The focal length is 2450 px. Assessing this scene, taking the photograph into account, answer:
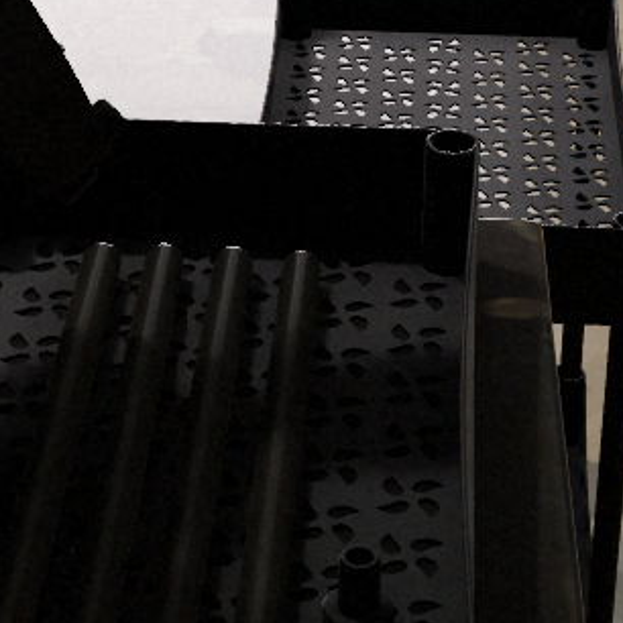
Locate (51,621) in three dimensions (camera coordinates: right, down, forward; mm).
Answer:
(-72, 87, 688)

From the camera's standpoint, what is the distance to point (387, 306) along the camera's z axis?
82.7 cm

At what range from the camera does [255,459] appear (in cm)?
75.3

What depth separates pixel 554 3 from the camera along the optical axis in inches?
54.29

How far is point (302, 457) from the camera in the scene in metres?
0.75

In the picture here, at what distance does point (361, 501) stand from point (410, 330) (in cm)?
9.5

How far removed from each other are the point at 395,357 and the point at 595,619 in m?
0.44

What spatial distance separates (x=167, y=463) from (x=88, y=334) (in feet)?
0.20

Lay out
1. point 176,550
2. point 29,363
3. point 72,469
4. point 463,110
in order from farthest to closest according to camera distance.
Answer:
point 463,110
point 29,363
point 72,469
point 176,550

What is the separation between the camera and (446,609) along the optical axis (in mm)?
694

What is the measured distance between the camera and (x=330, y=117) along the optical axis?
4.257 ft

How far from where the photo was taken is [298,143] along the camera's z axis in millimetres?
837

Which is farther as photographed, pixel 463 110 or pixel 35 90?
pixel 463 110

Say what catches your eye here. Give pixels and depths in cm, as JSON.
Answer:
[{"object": "dark grey pole", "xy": [204, 404], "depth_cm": 75.3}]

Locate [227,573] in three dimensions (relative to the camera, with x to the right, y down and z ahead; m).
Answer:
(-0.024, 0.075, 0.707)

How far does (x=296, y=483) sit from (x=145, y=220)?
0.16m

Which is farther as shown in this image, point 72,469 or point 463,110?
point 463,110

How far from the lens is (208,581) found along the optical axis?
704mm
